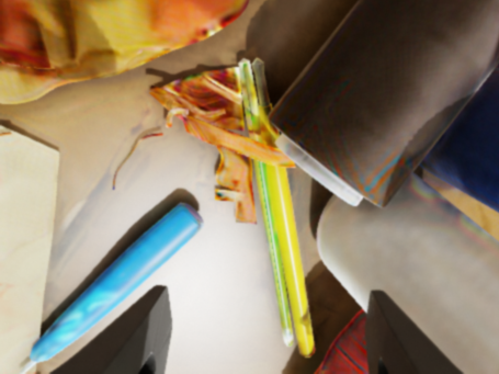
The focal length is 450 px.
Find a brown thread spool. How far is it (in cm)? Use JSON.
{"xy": [480, 11], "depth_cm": 13.3}
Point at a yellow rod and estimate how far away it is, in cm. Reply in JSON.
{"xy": [294, 293], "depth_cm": 20.7}
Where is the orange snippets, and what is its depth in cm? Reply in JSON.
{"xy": [203, 108], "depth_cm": 16.6}
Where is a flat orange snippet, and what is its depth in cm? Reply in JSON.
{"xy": [233, 166], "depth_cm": 17.8}
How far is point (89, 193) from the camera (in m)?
0.166
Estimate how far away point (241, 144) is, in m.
0.162
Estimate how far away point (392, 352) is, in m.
0.085
